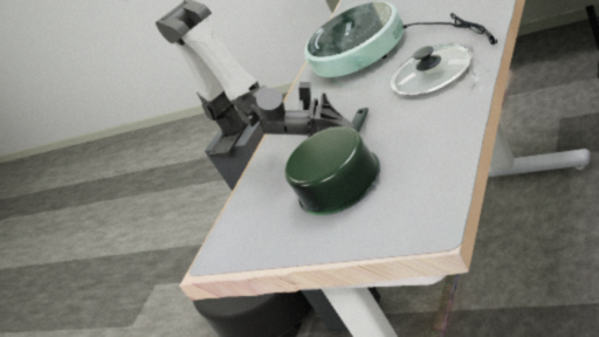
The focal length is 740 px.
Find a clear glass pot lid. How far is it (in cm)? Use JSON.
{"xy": [445, 61], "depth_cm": 166.8}
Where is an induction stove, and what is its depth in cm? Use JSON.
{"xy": [363, 43], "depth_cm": 181.9}
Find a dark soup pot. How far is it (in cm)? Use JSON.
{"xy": [339, 184], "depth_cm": 143.3}
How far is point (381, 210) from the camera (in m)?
1.409
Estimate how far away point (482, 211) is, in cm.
244.1
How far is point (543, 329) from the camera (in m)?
1.979
